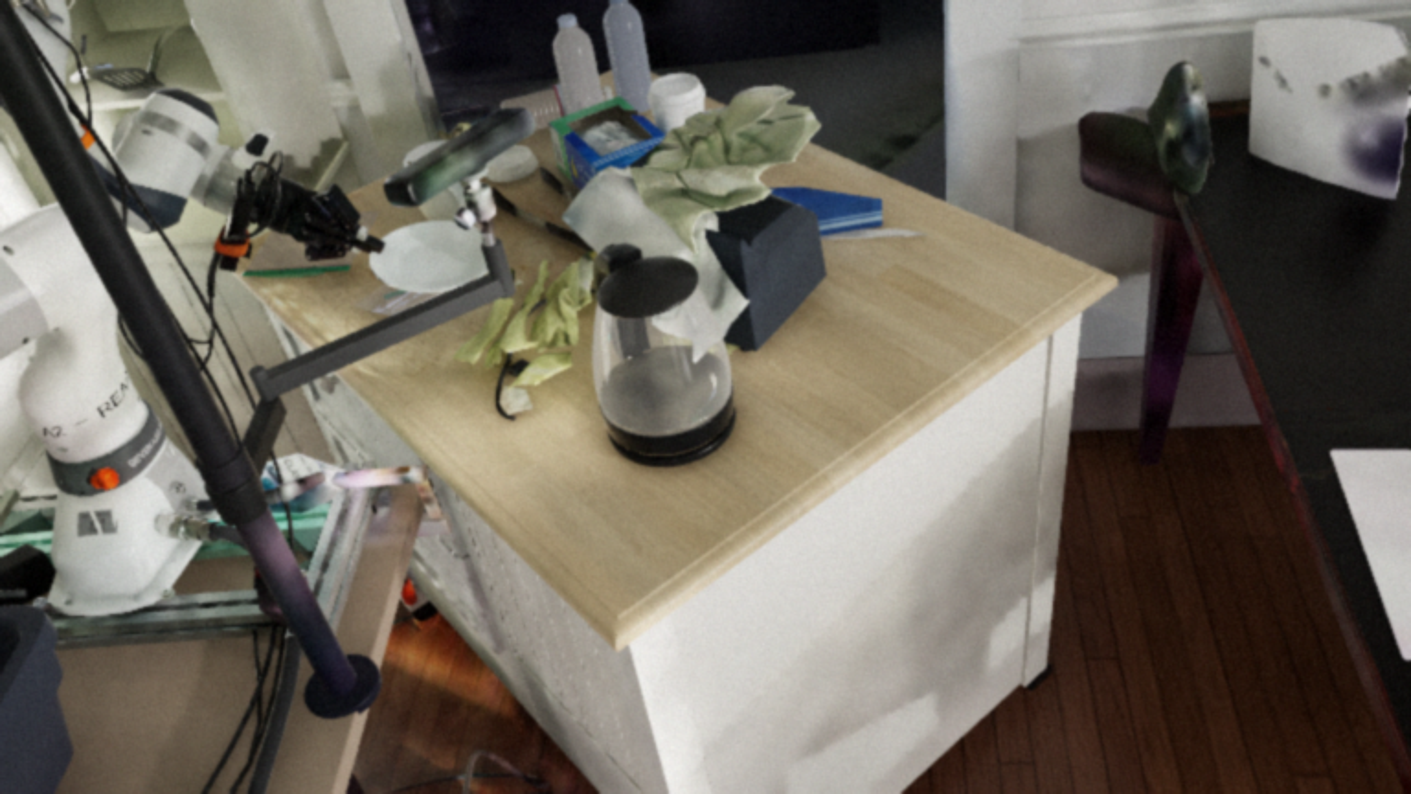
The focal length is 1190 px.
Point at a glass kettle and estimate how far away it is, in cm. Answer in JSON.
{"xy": [675, 399], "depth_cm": 127.6}
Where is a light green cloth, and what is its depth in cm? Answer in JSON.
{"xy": [568, 294], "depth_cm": 148.9}
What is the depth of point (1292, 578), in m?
2.183
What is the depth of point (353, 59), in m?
2.115
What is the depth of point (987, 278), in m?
1.533
